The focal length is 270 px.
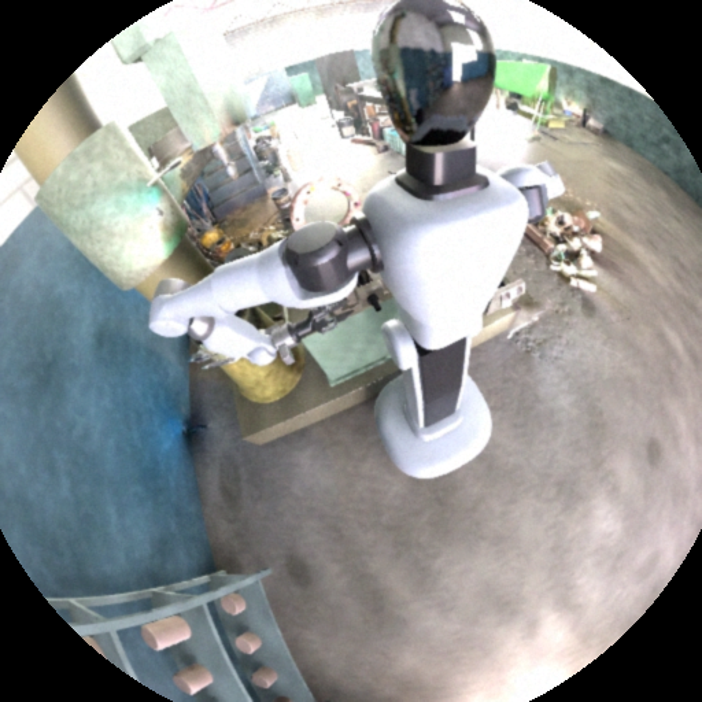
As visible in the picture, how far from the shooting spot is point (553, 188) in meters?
0.47

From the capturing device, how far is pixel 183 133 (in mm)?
773

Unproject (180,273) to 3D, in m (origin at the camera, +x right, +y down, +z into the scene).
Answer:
(-0.592, -0.269, 0.786)

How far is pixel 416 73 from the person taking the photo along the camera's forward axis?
16.8cm

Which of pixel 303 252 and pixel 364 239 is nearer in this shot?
pixel 303 252

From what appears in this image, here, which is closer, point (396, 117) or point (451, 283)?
point (396, 117)

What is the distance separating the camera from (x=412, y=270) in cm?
35.8

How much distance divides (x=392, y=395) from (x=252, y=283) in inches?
41.33

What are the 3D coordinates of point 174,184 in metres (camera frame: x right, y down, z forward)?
(-0.721, -0.682, 0.797)

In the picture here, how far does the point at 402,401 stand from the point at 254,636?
165.4 cm

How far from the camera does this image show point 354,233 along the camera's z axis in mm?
382

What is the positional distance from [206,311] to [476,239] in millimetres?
451

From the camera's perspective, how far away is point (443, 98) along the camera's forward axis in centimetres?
18.6

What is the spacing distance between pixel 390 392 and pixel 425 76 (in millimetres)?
1278

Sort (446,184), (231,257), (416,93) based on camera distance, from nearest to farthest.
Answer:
(416,93) → (446,184) → (231,257)

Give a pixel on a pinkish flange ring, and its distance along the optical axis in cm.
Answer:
(320,185), 79.4 cm

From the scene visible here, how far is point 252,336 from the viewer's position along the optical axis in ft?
2.30

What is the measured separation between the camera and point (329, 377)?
4.685 feet
